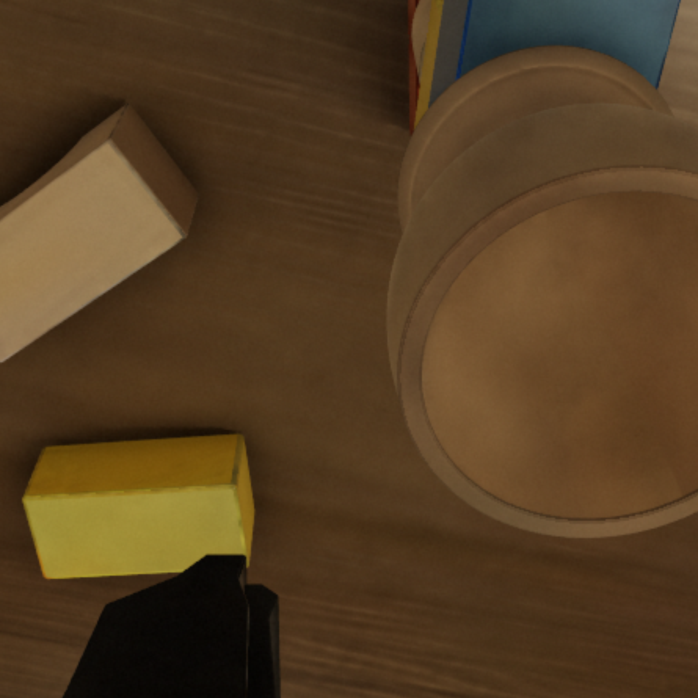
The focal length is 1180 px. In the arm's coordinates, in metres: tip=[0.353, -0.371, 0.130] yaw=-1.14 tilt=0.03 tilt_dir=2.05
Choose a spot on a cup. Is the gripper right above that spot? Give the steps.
Cup: at (557, 223)
Going straight down, the gripper lands at: (438, 307)
Gap right in the image: about 0.017 m
Gap up in the image: about 0.005 m
Image right, in the arm's axes = (cos(yaw), sin(yaw)) = (cos(-1.14), sin(-1.14)) = (0.418, -0.909)
Image up, in the arm's axes = (-sin(yaw), cos(yaw)) = (0.909, 0.418)
Move = gap right * image right + gap up * image up = 0.017 * (0.418, -0.909) + 0.005 * (0.909, 0.418) = (0.012, -0.013) m
Goal = tip + move = (0.353, -0.371) + (0.012, -0.013) = (0.365, -0.384) m
Distance to move = sqrt(0.012^2 + (-0.013)^2) = 0.018 m
Lined up (within 0.02 m)? 0.018 < 0.02, so yes
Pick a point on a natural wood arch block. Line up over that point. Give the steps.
Natural wood arch block: at (134, 192)
Going straight down, the gripper lands at: (438, 307)
Gap right in the image: about -0.061 m
Gap up in the image: about -0.034 m (measured parallel to the ground, though from here the point appears above the landing spot)
Image right, in the arm's axes = (cos(yaw), sin(yaw)) = (cos(-1.14), sin(-1.14)) = (0.418, -0.909)
Image up, in the arm's axes = (-sin(yaw), cos(yaw)) = (0.909, 0.418)
Move = gap right * image right + gap up * image up = -0.061 * (0.418, -0.909) + (-0.034) * (0.909, 0.418) = (-0.056, 0.041) m
Goal = tip + move = (0.353, -0.371) + (-0.056, 0.041) = (0.297, -0.330) m
Distance to move = sqrt((-0.056)^2 + 0.041^2) = 0.069 m
Lined up before the move (within 0.02 m)? 0.069 >= 0.02, so no
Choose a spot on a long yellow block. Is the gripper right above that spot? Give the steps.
Long yellow block: at (130, 505)
Going straight down, the gripper lands at: (438, 307)
Gap right in the image: about -0.070 m
Gap up in the image: about -0.125 m
Image right, in the arm's axes = (cos(yaw), sin(yaw)) = (cos(-1.14), sin(-1.14)) = (0.418, -0.909)
Image up, in the arm's axes = (-sin(yaw), cos(yaw)) = (0.909, 0.418)
Move = gap right * image right + gap up * image up = -0.070 * (0.418, -0.909) + (-0.125) * (0.909, 0.418) = (-0.143, 0.011) m
Goal = tip + move = (0.353, -0.371) + (-0.143, 0.011) = (0.210, -0.360) m
Distance to move = sqrt((-0.143)^2 + 0.011^2) = 0.143 m
Lined up (within 0.02 m)? 0.143 >= 0.02, so no
